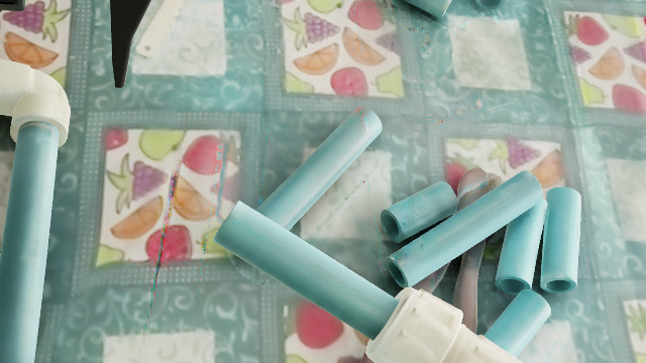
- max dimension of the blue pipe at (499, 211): 10.3 cm
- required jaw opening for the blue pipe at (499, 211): 2.0 cm
